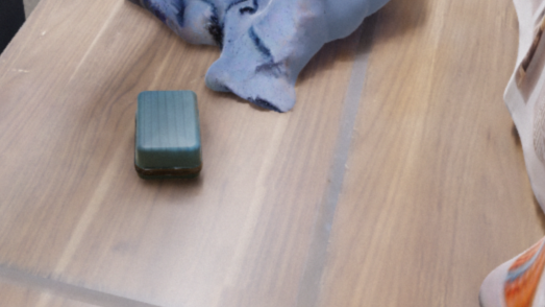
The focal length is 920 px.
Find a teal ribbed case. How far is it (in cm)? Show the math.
Pixel: (163, 148)
Edges: (135, 129), (199, 129)
Apparent span = 199 − 135 = 64 px
Real span ≈ 7.5 cm
Distance from the camera = focal length × real span / apparent span = 920 × 7.5 / 64 = 107.8 cm
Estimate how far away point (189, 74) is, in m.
1.228
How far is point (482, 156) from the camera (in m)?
1.120
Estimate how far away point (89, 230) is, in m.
1.028
